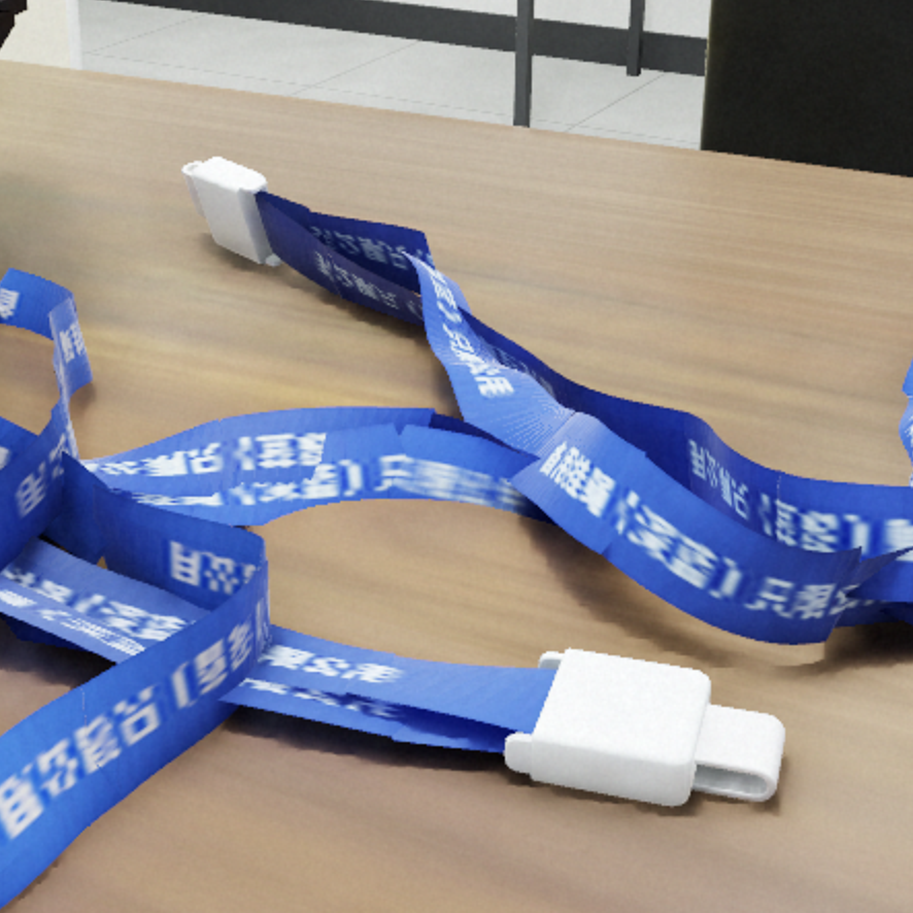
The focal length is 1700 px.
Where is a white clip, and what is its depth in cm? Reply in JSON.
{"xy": [627, 714], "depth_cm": 26.2}
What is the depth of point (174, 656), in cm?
26.6
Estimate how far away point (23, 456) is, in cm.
30.8
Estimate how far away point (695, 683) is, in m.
0.269
